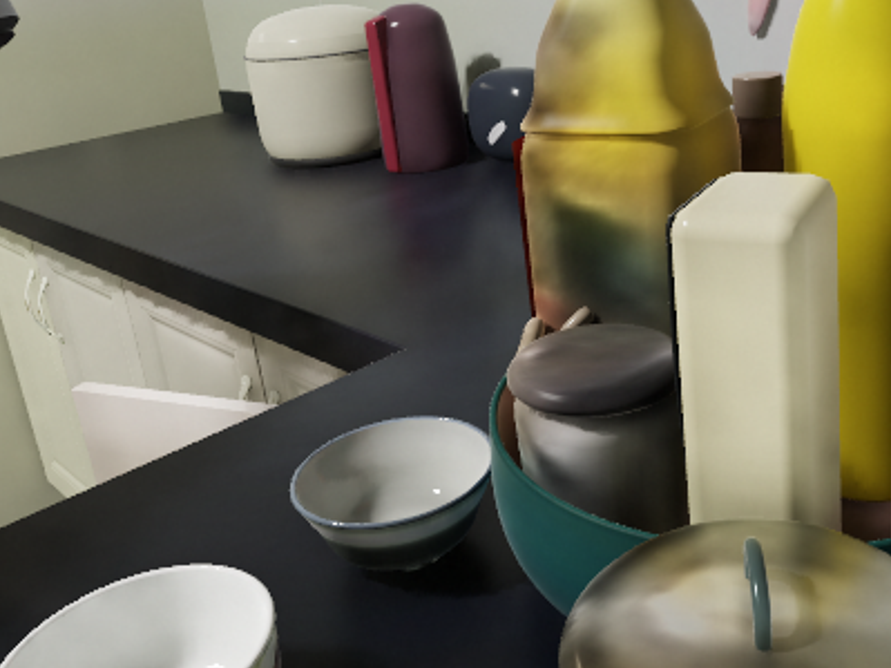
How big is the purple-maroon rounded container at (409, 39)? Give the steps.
Physical span ≈ 23.6 cm
Edges: (404, 2), (428, 171)
Span in the image = √((428 − 404)² + (171 − 2)²) = 171 px
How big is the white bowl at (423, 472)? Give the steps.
Physical span ≈ 10.0 cm
Edges: (290, 493), (484, 493)
Span in the image = 484 − 290 = 194 px
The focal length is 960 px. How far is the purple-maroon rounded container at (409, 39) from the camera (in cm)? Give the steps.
Depth = focal length × physical span / span in the image = 960 × 23.6 / 171 = 132.5 cm
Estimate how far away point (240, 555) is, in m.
0.525
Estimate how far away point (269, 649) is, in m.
0.381
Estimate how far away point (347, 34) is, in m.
1.416
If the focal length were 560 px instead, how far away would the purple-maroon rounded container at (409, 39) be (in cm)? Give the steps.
Depth = focal length × physical span / span in the image = 560 × 23.6 / 171 = 77.3 cm
